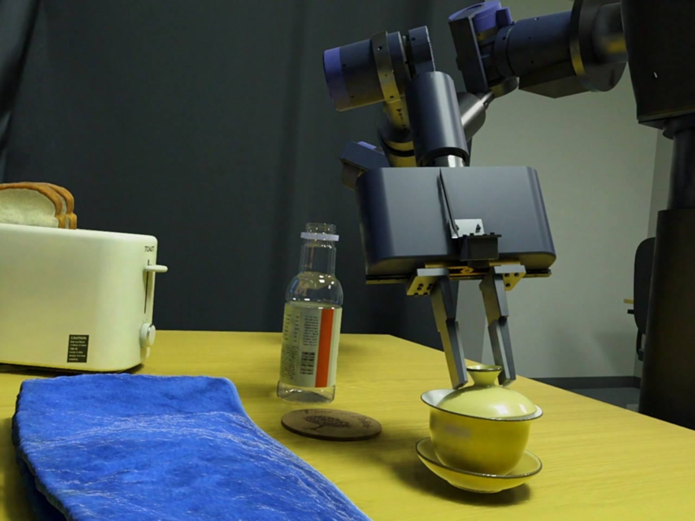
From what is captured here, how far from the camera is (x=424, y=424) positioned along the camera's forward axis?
0.65 m

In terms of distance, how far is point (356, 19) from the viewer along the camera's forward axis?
5.170 feet

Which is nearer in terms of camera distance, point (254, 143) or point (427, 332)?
point (254, 143)

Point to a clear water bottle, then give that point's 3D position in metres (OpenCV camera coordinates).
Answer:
(298,385), at (-0.051, 0.131, 0.677)

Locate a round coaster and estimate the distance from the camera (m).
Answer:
(341, 422), 0.610 m

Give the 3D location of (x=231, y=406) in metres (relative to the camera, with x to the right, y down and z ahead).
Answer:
(-0.098, 0.123, 0.546)

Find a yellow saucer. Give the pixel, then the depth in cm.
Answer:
(489, 485), 45.1 cm

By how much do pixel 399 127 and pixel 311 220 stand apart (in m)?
0.86

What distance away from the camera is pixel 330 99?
1577 mm

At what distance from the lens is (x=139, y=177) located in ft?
4.40

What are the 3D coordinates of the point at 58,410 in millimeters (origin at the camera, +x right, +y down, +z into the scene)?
(-215, 112, 482)

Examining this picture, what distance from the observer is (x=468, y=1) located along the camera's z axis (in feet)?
5.66

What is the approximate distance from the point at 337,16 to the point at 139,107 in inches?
21.31

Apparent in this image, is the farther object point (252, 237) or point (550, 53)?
point (252, 237)

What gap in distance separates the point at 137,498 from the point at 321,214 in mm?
1293

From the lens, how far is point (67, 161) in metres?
1.28

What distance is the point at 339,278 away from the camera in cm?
161.8

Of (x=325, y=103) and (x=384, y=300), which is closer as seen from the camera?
(x=325, y=103)

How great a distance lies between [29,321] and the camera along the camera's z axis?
697 millimetres

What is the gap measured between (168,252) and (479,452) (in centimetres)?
105.2
